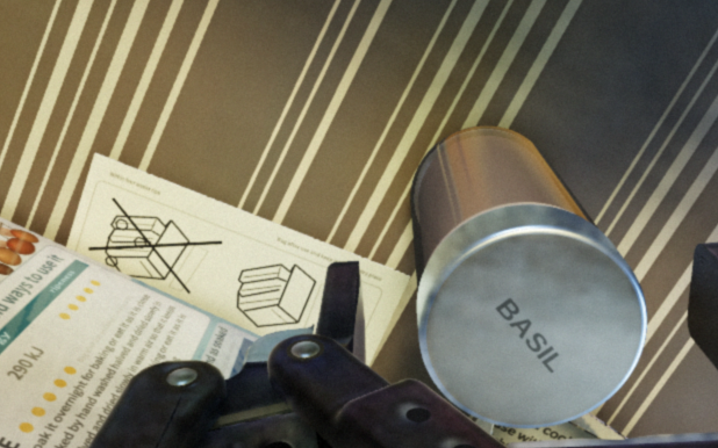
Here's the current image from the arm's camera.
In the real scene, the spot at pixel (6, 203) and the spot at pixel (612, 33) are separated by one hundred eighty-nine millimetres, point to point.
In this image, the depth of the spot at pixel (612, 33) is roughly two hundred twenty millimetres.
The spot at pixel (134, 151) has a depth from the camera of two hundred thirty-seven millimetres.
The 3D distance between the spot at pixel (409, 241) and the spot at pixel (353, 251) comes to eighteen millimetres.
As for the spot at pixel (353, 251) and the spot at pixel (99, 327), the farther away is the spot at pixel (353, 251).
